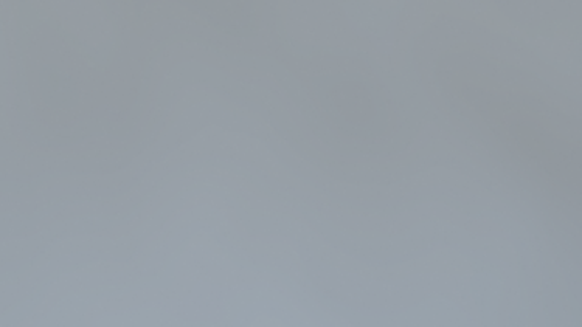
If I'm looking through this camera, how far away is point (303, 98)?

The camera is separated from point (303, 98) by 4.29 m.

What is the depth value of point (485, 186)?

Point (485, 186) is at a depth of 4.26 m.

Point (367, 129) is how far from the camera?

The distance from the camera to point (367, 129) is 4.28 m.

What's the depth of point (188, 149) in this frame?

Seen from the camera, point (188, 149) lies at a depth of 4.40 m.

